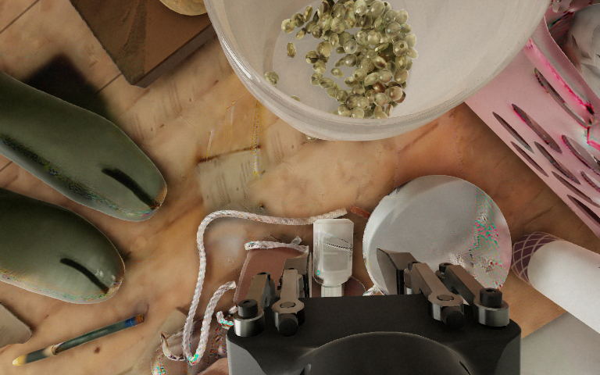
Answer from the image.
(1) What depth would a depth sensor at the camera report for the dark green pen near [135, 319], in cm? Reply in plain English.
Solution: Seen from the camera, the dark green pen near [135, 319] lies at a depth of 33.0 cm.
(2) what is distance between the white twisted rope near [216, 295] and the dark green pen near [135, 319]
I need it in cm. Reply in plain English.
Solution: A straight line from the white twisted rope near [216, 295] to the dark green pen near [135, 319] would be 9.5 cm long.
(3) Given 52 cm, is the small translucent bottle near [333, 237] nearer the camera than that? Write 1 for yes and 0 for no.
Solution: 1
